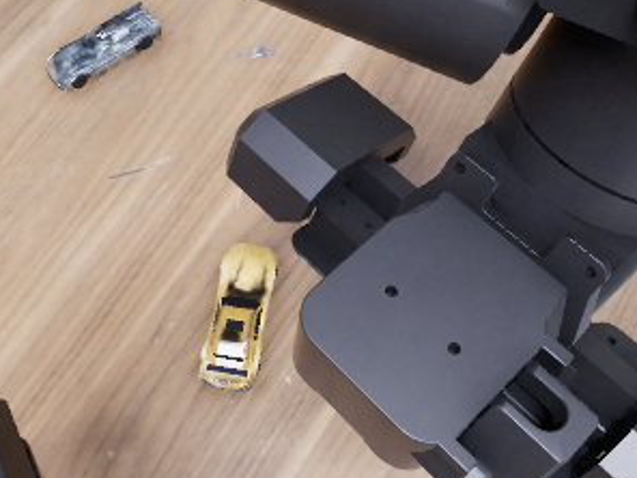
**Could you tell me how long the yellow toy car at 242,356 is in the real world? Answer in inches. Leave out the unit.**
3.0

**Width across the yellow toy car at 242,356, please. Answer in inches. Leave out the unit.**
1.0

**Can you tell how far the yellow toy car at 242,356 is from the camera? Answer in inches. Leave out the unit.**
15.1

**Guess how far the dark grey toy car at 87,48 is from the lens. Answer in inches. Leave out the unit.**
19.1

